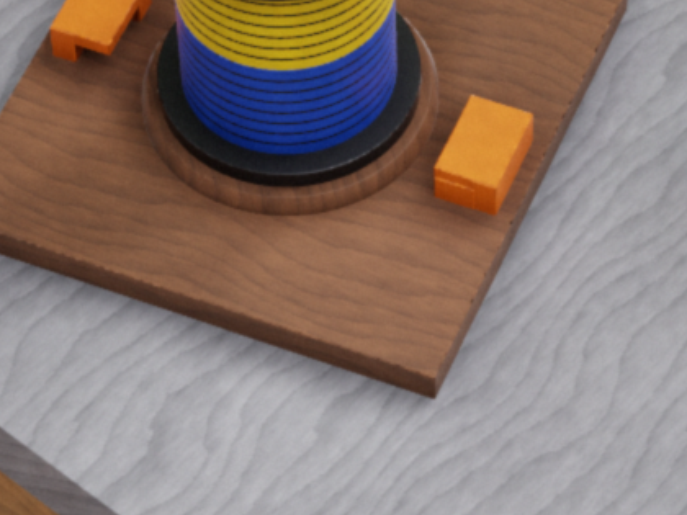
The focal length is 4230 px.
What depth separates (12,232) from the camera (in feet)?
3.107

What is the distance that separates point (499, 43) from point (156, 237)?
3.75 inches

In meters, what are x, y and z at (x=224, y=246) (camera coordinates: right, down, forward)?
(-0.026, -0.003, 0.943)

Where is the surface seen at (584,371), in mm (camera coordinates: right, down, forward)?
(53, 25, 932)

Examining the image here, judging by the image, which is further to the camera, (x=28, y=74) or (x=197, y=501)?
(x=28, y=74)

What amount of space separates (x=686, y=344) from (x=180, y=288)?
113mm

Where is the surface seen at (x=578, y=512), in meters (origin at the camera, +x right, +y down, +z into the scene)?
(0.051, 0.055, 0.910)

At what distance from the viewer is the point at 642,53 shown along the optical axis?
3.233 feet

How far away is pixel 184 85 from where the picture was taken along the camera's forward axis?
0.954 meters

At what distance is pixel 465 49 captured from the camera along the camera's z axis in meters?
0.975

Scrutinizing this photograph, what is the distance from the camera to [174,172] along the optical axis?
955 millimetres

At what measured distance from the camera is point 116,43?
0.979 m

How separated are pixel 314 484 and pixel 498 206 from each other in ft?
0.260

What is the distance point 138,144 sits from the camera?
3.153 feet

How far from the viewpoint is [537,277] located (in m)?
0.948

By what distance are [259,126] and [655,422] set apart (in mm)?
109

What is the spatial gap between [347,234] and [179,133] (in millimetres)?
45

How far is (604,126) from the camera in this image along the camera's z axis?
38.29 inches

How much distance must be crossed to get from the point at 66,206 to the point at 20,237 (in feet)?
0.043
